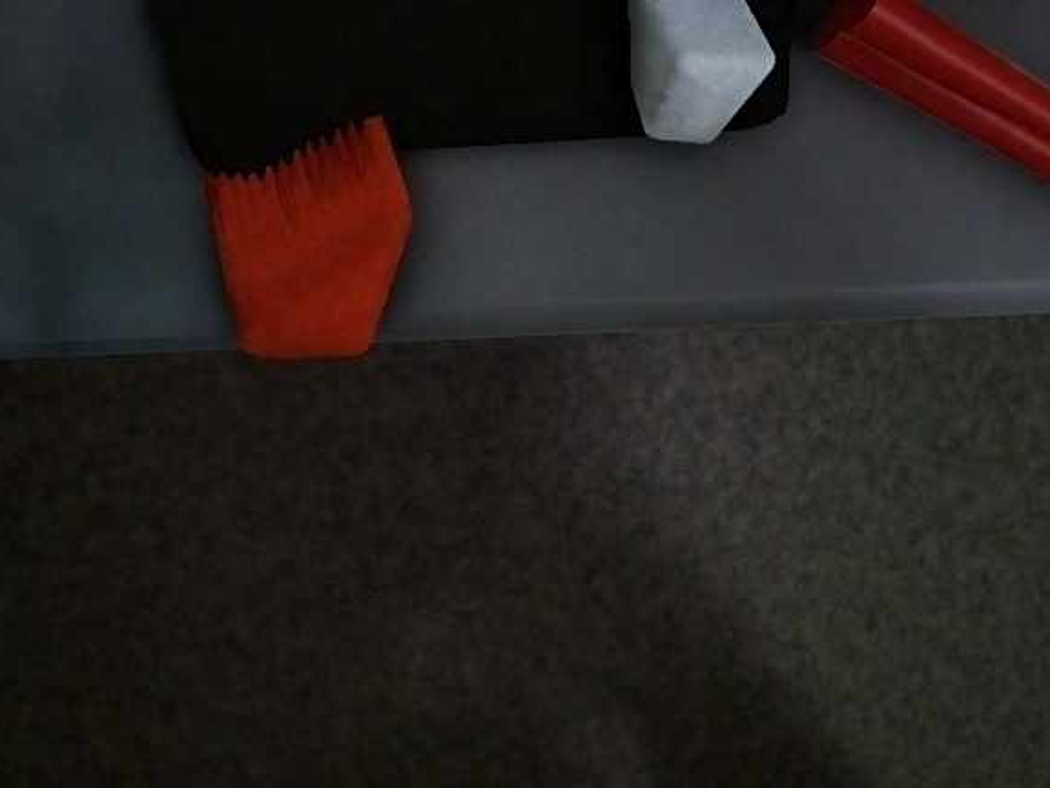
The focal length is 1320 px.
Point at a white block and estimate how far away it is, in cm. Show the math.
Position in the image: (724, 51)
Edges: (630, 72), (768, 72)
Span in the image = 768 - 630 = 138 px
True span ~ 4.1 cm
Distance = focal length * true span / span in the image = 1320 * 4.1 / 138 = 39.2 cm
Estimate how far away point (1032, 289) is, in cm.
43.4
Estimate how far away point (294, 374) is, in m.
0.833
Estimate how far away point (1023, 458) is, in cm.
94.9
